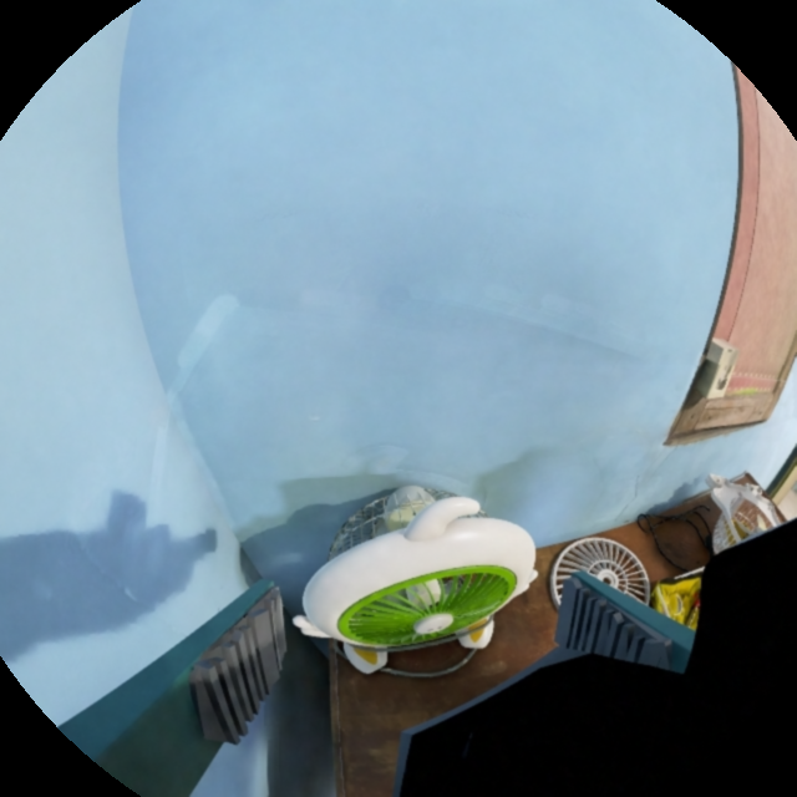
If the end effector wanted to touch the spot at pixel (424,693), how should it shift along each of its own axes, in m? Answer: 0.02 m right; 0.27 m down; 0.25 m forward
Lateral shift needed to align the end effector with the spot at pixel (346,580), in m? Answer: 0.05 m left
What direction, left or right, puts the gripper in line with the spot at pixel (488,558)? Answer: right
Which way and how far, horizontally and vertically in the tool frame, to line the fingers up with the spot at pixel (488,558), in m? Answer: 0.07 m right; 0.05 m down
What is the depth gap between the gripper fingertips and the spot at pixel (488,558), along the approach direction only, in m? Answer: 0.17 m
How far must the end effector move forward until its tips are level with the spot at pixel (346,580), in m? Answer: 0.16 m
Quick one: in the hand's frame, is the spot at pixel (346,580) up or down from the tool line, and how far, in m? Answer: 0.06 m down
